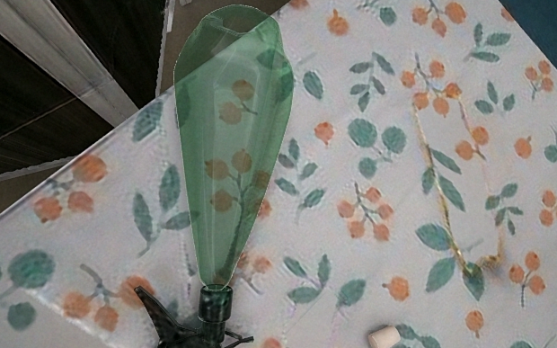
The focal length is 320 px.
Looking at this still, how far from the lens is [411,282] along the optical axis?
0.340 meters

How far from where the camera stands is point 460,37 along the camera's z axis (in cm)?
39.3

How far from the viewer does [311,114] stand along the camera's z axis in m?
0.347

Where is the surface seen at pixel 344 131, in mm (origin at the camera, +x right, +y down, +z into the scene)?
(74, -46, 351)

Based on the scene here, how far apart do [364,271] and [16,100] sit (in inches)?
20.69

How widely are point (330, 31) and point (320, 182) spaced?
17.2 cm

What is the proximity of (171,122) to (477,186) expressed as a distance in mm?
352

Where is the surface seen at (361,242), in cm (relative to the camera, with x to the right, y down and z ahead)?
(9.0, 7.4, 33.7)

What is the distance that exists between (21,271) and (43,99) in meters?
0.309

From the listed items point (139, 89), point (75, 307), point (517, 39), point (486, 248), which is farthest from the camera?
point (139, 89)

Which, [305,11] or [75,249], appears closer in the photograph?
[75,249]

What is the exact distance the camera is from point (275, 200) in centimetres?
32.8

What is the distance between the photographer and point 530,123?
393 mm

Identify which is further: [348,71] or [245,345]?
[348,71]

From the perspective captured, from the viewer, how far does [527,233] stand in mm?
372

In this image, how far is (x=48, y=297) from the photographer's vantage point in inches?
11.21

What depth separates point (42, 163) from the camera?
748mm
